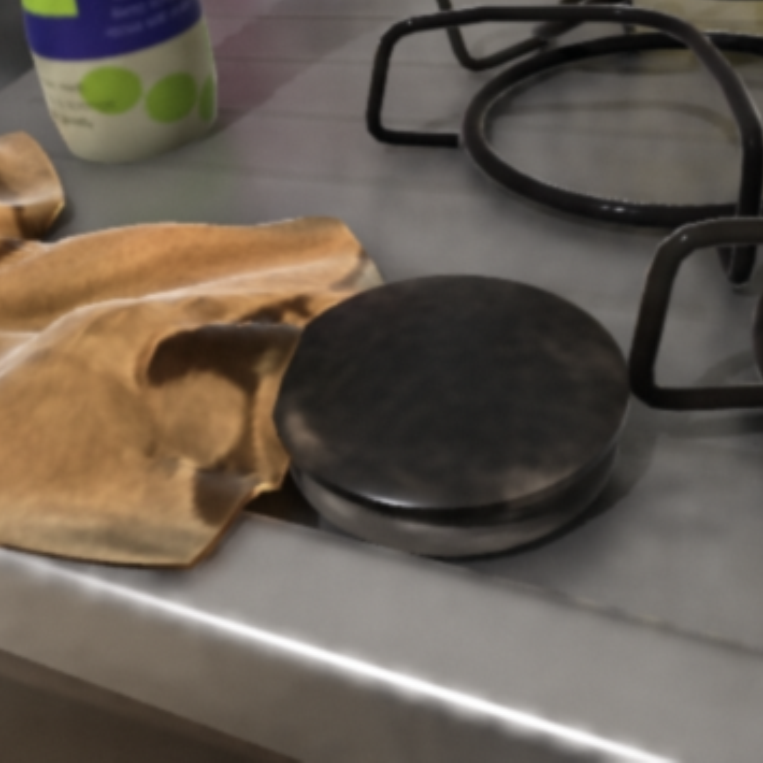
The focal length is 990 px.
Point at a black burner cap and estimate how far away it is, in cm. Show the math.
Location: (377, 402)
Edge pixels: (283, 374), (616, 453)
Apparent span = sqrt((616 - 283)^2 + (453 - 374)^2) = 342 px
Physical span: about 7.2 cm
Depth = focal length * physical span / apparent span = 990 * 7.2 / 342 = 20.8 cm
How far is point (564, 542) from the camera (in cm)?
20.0
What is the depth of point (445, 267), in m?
0.286
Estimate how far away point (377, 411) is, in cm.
20.6
